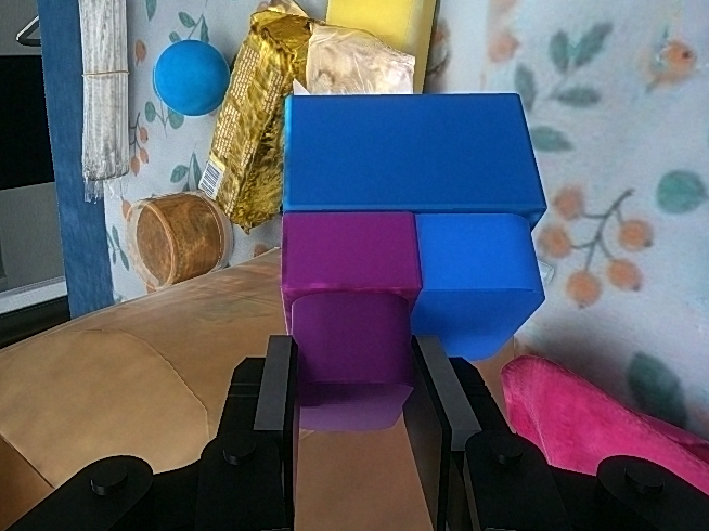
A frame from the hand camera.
L/R of the blue round toy at (204, 82) w.r.t. gripper = Left
jaw tip to the blue toy brick at (329, 158) distance = 2.1 inches
jaw tips to the blue round toy at (204, 82) forward along the gripper's pointing direction = 13.9 inches
hand-cam up/down offset from the gripper axis to the blue round toy at (204, 82) = 2.0 inches up
